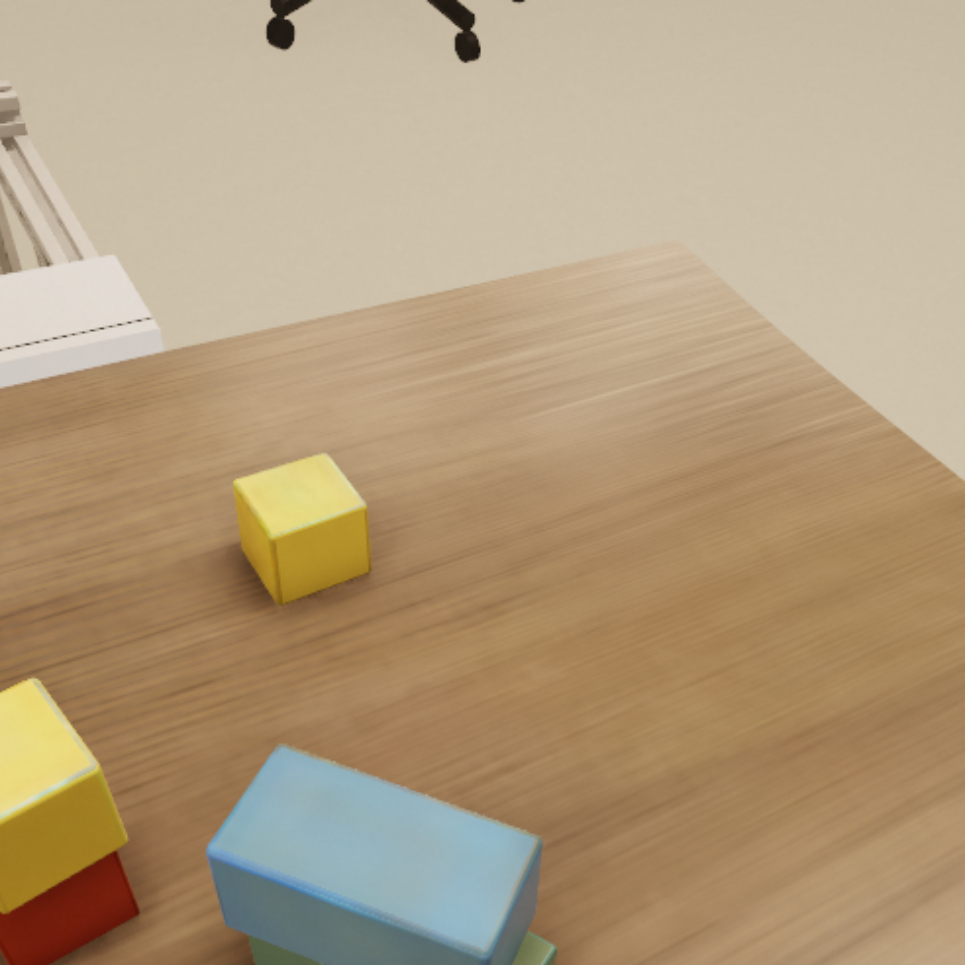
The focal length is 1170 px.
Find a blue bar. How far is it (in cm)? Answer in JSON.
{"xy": [456, 948], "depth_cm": 21.9}
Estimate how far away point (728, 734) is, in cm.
33.6
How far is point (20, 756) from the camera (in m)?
0.238
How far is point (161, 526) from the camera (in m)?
0.369
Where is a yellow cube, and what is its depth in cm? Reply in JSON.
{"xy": [324, 516], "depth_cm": 33.9}
